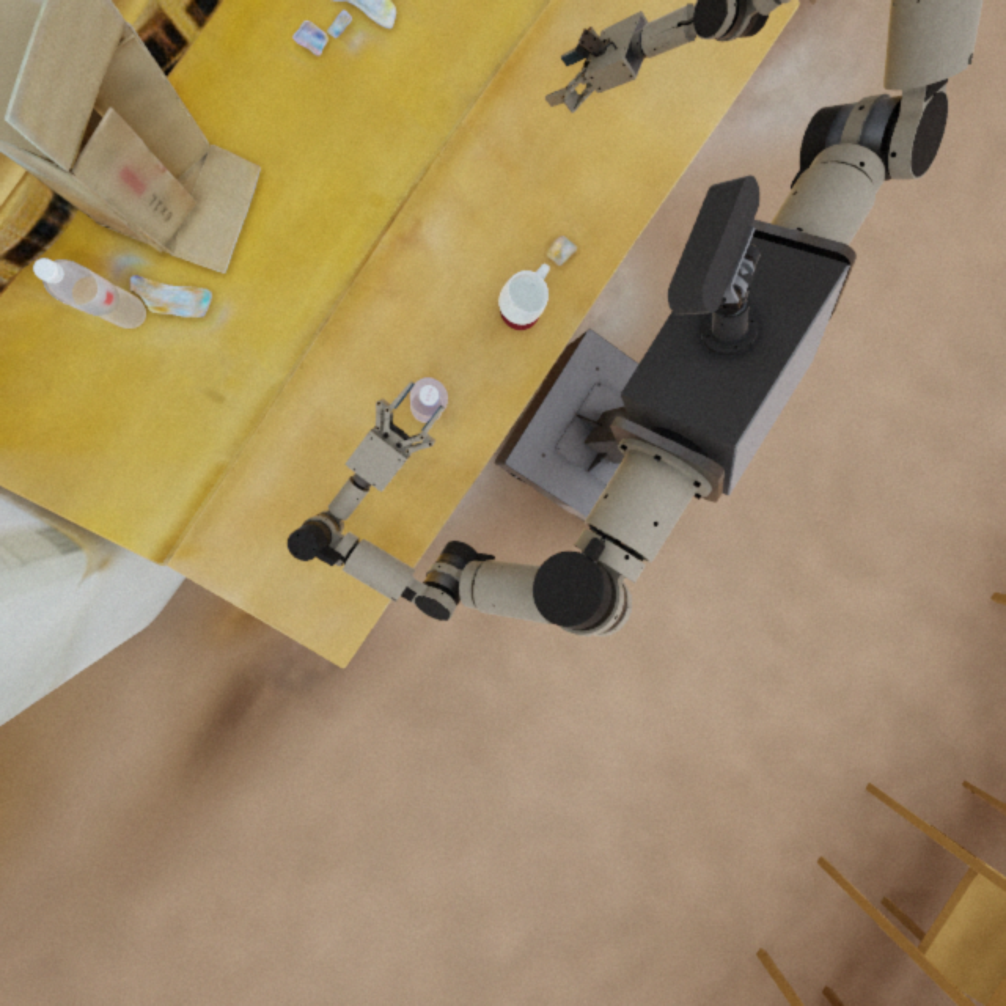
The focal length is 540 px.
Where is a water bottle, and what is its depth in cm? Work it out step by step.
Position in the image: (109, 304)
Edge pixels: (87, 312), (104, 278)
Apparent size = sqrt((104 - 87)^2 + (312 - 278)^2) = 38 px
Real size: about 6.3 cm
Distance = focal length * real size / apparent size = 540 * 6.3 / 38 = 89.5 cm
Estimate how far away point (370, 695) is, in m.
1.937
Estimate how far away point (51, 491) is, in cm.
101.0
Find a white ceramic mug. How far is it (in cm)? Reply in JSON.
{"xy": [527, 305], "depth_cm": 116.6}
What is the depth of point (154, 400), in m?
1.025
